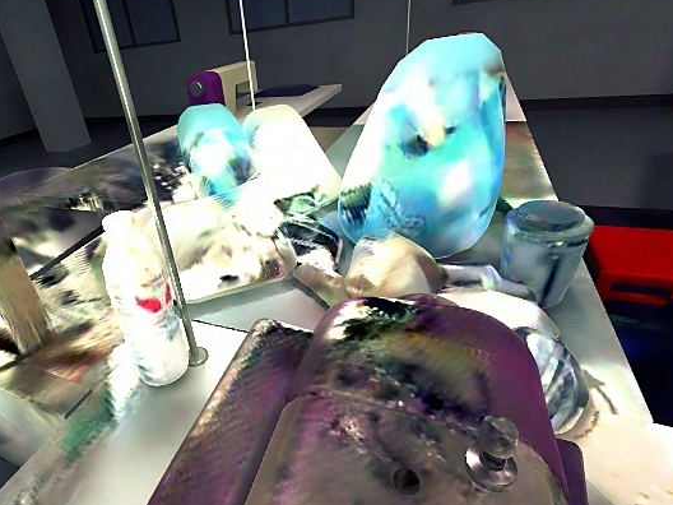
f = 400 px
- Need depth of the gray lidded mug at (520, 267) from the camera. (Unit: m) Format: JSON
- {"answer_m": 0.554}
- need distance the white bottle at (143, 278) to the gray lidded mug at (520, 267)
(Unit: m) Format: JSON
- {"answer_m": 0.456}
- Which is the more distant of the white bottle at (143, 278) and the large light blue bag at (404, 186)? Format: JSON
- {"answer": "large light blue bag"}
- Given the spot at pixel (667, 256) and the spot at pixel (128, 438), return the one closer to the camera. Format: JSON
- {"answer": "spot at pixel (128, 438)"}
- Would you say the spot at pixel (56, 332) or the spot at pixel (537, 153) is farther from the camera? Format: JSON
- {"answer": "spot at pixel (537, 153)"}
